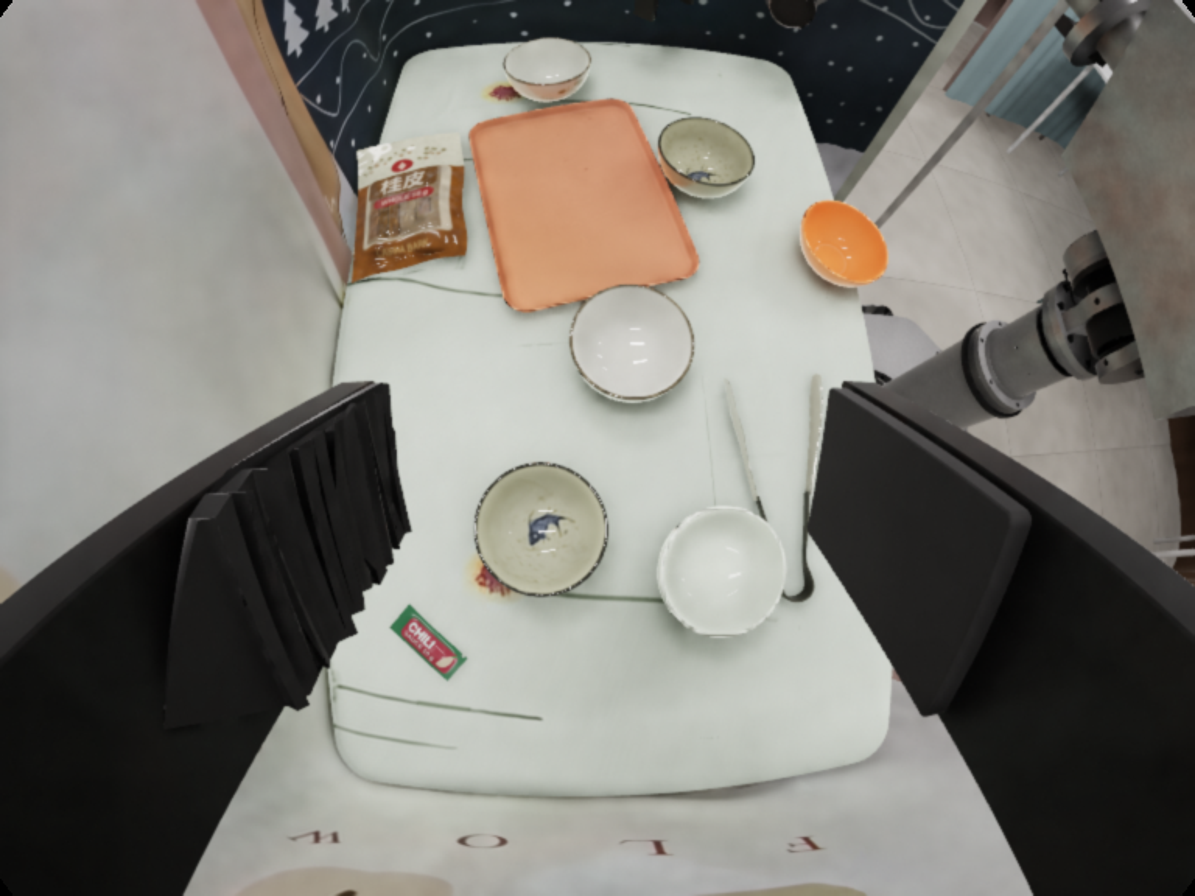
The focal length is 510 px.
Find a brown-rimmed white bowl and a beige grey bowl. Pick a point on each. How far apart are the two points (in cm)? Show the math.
Brown-rimmed white bowl: at (644, 341), depth ≈ 50.5 cm
Beige grey bowl: at (514, 531), depth ≈ 46.6 cm
Difference across the image ≈ 22.4 cm
Depth difference = 50.5 - 46.6 = 3.9 cm
Straight-line distance = √(difference across the image² + depth difference²) = √(22.4² + 3.9²) = 22.7 cm
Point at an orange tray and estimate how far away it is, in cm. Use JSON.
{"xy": [590, 203], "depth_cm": 54.3}
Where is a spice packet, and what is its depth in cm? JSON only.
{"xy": [391, 237], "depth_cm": 50.9}
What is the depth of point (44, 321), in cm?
13.5
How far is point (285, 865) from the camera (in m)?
0.213
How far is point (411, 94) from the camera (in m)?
0.578
